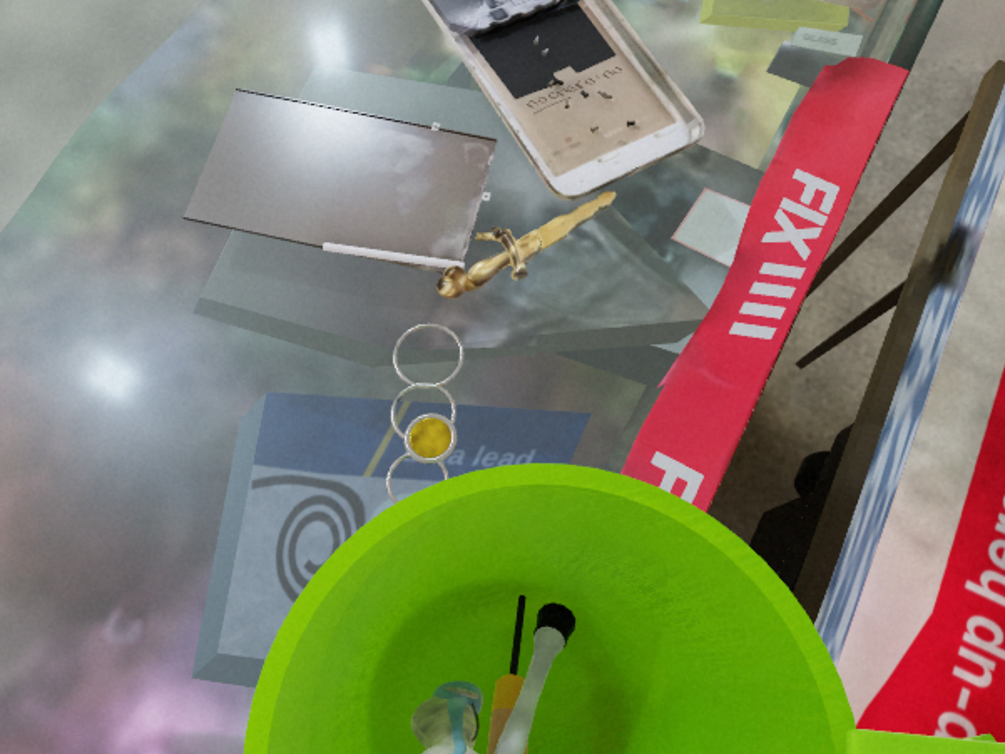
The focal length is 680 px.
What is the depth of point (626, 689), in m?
0.235
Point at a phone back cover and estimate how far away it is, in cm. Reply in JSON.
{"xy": [544, 129], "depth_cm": 31.6}
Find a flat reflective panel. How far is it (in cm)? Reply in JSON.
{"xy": [335, 189], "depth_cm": 30.8}
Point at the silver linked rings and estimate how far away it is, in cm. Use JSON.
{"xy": [422, 437], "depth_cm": 27.3}
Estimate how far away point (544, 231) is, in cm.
29.8
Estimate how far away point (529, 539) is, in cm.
18.8
